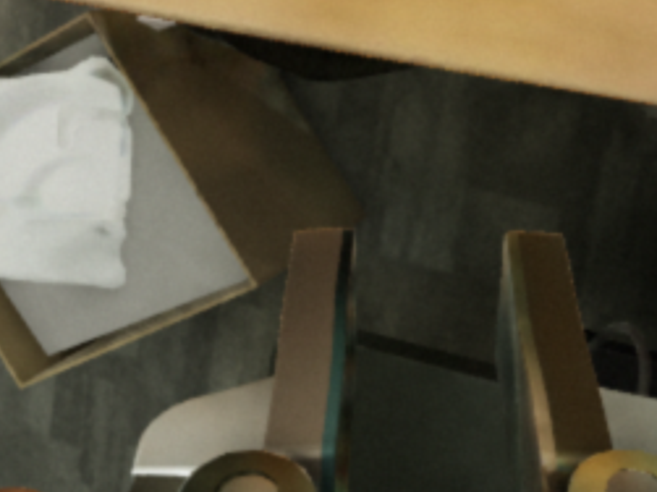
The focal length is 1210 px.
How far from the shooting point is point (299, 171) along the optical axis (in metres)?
1.282

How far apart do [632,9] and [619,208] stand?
0.891 m

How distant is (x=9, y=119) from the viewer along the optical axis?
1133mm

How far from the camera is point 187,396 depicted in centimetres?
149.4

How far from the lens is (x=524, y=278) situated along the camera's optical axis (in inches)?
5.24

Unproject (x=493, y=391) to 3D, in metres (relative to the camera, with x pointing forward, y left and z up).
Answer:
(0.508, -0.069, -0.061)

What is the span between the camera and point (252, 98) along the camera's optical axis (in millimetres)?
1283

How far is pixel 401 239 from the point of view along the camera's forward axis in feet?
4.399

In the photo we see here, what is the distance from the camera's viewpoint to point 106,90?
3.806 feet

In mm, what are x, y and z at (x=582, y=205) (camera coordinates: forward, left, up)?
(1253, -265, 42)

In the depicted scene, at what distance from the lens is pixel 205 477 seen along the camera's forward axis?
107mm

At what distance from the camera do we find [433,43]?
400 mm

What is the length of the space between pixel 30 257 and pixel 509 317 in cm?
108.7

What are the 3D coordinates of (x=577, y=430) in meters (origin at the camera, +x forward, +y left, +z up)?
(0.114, -0.023, -0.017)
